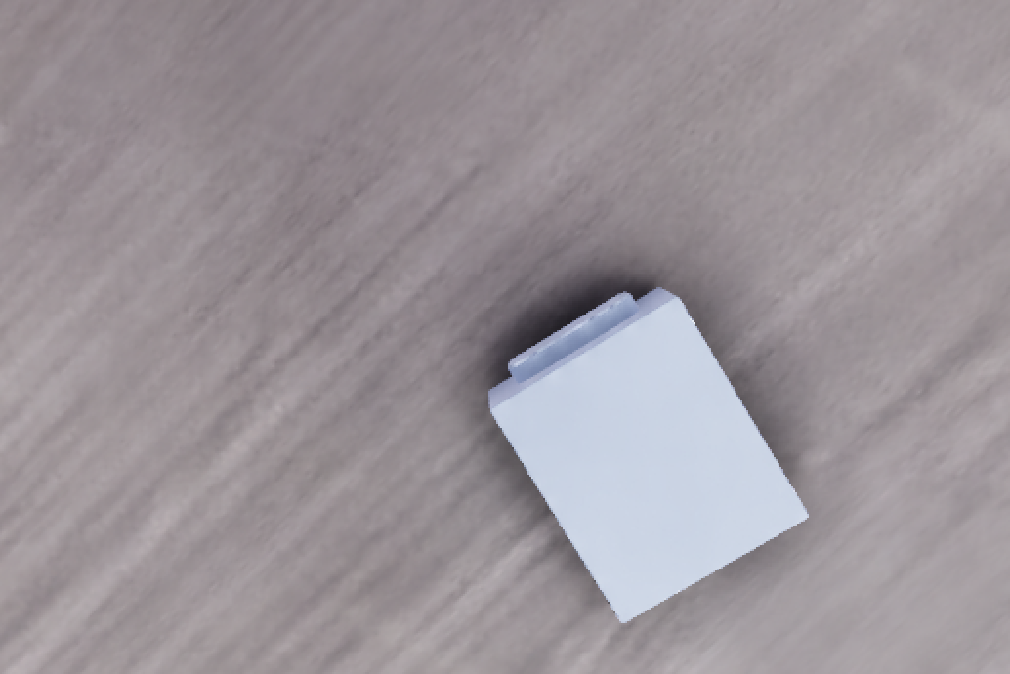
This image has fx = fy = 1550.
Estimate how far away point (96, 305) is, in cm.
16.0
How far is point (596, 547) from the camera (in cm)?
14.6
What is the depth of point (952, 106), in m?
0.150
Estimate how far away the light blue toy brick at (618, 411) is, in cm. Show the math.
Actual size: about 2.7 cm
Edges: (566, 324), (714, 571)
Size in pixels = sqrt((714 - 566)^2 + (571 - 324)^2) = 288 px
Depth = focal length * actual size / size in pixels = 1550 * 2.7 / 288 = 14.5 cm
